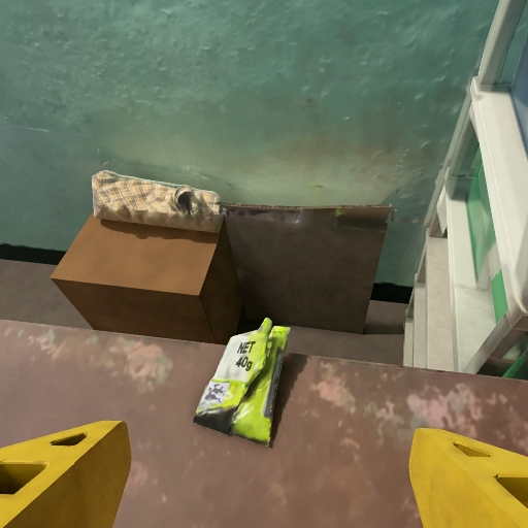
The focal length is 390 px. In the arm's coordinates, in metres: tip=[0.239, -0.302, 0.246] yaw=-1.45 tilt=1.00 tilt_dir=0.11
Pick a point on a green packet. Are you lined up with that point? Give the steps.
Green packet: at (219, 414)
Spot straight below the gripper: (268, 516)
Offset right in the image ≈ -0.040 m
Offset up in the image ≈ 0.067 m
Image right, in the arm's axes = (cos(yaw), sin(yaw)) = (cos(-1.45), sin(-1.45)) = (0.121, -0.993)
Image up, in the arm's axes = (-sin(yaw), cos(yaw)) = (0.993, 0.121)
Move = offset right · image right + offset up · image up = -0.040 · (0.121, -0.993) + 0.067 · (0.993, 0.121) = (0.062, 0.048) m
New position = tip + move = (0.239, -0.302) + (0.062, 0.048) = (0.301, -0.254) m
Length of the move = √(0.062² + 0.048²) = 0.078 m
Lined up (within 0.02 m)? 0.078 ≥ 0.02, so no
